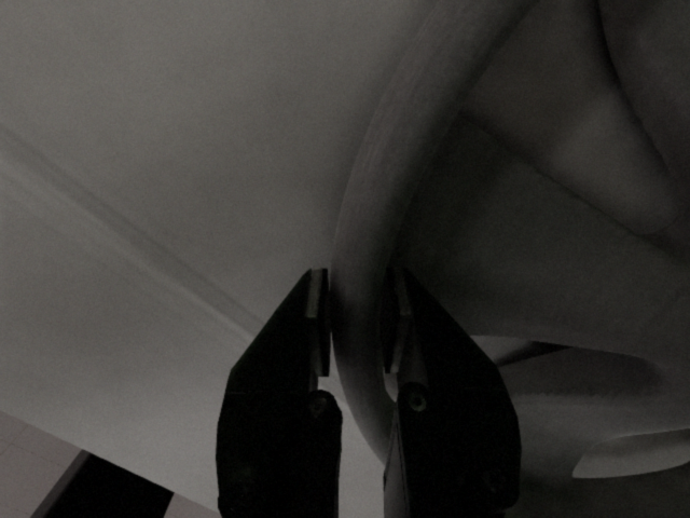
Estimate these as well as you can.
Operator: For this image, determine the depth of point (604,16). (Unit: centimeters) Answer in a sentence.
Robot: Point (604,16) sits 9.2 centimeters from the camera.
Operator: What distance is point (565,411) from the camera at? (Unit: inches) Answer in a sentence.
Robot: The distance from the camera to point (565,411) is 5.3 inches.
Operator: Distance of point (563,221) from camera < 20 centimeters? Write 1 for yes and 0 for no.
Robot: 1
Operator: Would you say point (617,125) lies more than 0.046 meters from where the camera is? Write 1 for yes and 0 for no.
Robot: 1
